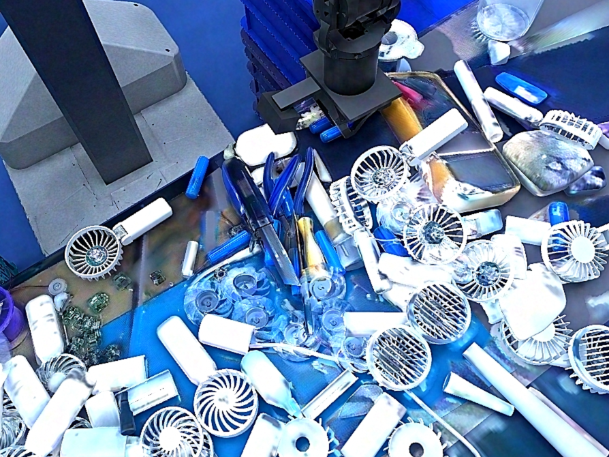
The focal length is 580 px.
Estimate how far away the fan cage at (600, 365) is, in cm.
51.4
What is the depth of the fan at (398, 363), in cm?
52.8
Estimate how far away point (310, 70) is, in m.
0.633
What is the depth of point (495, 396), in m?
0.545
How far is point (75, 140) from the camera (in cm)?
138.1
